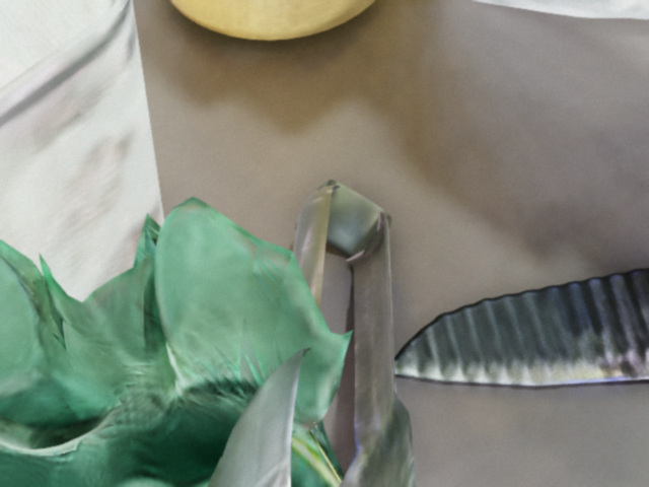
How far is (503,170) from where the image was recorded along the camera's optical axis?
701 millimetres

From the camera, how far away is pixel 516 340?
0.656 m

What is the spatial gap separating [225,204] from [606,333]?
0.123 meters

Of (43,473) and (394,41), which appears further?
(394,41)

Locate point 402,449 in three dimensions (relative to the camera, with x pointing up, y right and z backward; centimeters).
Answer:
(-4.8, 1.8, -54.0)

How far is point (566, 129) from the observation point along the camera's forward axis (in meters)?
0.711

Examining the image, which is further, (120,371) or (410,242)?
(410,242)

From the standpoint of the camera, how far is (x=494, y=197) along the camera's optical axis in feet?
2.280

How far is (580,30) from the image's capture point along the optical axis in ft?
2.421

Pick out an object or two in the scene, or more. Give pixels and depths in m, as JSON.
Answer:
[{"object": "black serrated knife", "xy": [512, 339], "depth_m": 0.656}]

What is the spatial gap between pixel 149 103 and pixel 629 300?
0.166m

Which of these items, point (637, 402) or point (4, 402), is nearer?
point (4, 402)

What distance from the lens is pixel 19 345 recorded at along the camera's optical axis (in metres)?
0.560

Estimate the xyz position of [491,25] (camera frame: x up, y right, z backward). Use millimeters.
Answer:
(69, 53, -741)

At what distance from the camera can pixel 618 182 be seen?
0.696m

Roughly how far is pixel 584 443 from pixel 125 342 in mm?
144

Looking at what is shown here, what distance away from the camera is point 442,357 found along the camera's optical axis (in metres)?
0.654

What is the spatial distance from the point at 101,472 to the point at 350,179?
172 millimetres
